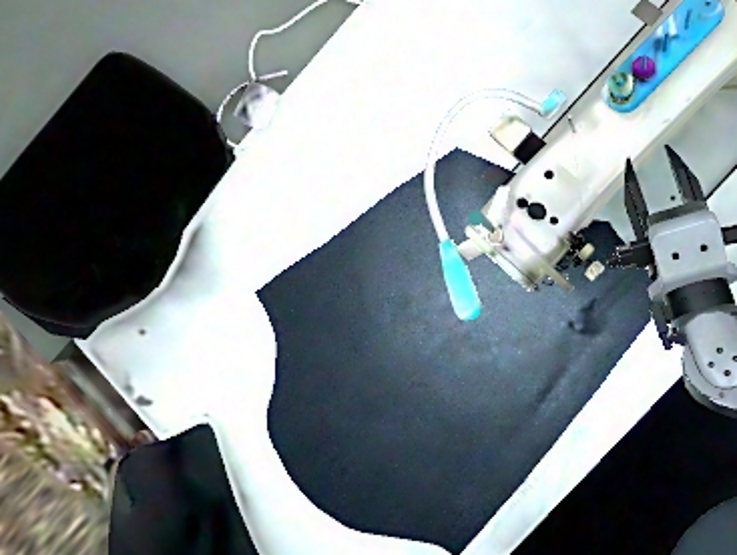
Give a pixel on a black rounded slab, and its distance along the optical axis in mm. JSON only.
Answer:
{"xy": [105, 175], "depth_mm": 1197}

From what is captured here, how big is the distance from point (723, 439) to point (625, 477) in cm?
18.2

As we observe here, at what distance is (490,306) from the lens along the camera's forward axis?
1176 millimetres

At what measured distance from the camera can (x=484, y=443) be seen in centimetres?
117.0

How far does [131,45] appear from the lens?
1.317 metres

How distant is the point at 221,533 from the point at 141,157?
1.521 feet

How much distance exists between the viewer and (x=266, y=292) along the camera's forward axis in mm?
1243

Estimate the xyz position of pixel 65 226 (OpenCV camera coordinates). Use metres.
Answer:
(-0.371, -0.062, 1.211)

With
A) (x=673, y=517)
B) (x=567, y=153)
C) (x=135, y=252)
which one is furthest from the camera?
(x=673, y=517)

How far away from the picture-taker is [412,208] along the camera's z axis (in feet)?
3.949

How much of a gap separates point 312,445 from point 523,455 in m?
0.249

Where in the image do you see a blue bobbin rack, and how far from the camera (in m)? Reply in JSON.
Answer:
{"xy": [693, 25], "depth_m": 0.920}

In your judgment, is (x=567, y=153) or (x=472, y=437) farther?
(x=472, y=437)

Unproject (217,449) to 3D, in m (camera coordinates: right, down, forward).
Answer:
(-0.186, 0.210, 1.243)

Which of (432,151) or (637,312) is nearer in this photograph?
(432,151)

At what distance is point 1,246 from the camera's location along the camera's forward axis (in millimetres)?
1239

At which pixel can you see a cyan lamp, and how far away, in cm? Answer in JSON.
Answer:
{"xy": [454, 284], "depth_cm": 98.9}

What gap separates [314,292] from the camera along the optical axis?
4.026ft

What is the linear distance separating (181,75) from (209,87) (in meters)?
0.044

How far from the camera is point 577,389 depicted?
3.771 feet
